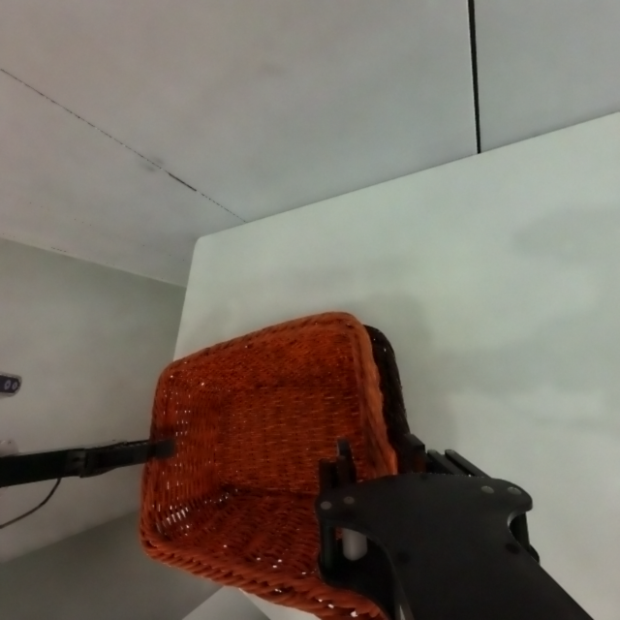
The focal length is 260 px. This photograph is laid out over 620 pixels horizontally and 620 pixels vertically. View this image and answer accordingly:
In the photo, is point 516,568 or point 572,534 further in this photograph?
point 572,534

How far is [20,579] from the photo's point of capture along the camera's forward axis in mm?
808

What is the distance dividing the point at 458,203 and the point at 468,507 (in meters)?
0.303

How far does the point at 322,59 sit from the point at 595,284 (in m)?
0.310

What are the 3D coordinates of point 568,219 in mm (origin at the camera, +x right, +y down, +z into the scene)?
(242, -85, 239)

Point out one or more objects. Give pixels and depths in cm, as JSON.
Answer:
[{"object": "orange basket", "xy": [313, 346], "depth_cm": 25.9}]

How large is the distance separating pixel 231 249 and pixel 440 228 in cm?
40.3

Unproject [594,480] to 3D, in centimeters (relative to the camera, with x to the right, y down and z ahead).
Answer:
(22.4, 13.4, 20.1)

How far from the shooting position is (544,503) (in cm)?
21.3

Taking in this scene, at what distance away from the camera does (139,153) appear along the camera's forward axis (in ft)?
1.217

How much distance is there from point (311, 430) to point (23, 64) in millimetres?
485

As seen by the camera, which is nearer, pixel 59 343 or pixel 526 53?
pixel 526 53

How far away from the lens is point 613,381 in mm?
205

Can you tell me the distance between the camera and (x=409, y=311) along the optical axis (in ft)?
1.005

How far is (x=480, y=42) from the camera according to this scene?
20.1 cm

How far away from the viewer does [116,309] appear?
1128 mm

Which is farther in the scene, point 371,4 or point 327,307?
point 327,307

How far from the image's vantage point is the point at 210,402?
36.4 centimetres
